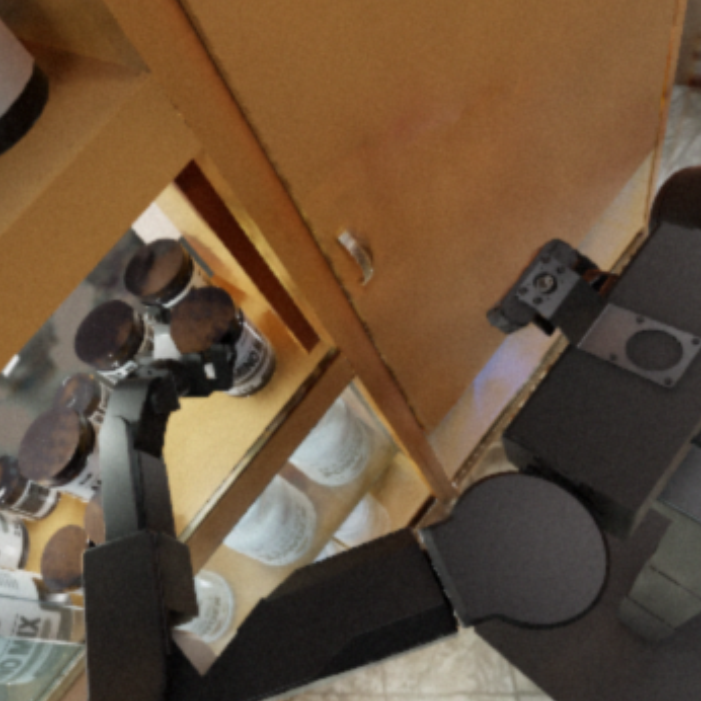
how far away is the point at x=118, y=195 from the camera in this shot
I'd say 51.6 centimetres.

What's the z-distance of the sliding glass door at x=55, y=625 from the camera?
75.6 centimetres from the camera.

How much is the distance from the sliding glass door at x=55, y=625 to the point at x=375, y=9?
About 90.2 centimetres, straight-line.

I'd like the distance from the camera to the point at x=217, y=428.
Close to 96.2 centimetres.

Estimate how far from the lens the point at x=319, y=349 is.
About 97.9 centimetres from the camera.

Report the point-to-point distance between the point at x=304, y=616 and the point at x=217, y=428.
Somewhere around 49.7 centimetres.

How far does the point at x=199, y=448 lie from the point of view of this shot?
Around 95.4 centimetres.

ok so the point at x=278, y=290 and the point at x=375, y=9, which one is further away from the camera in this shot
Probably the point at x=278, y=290.

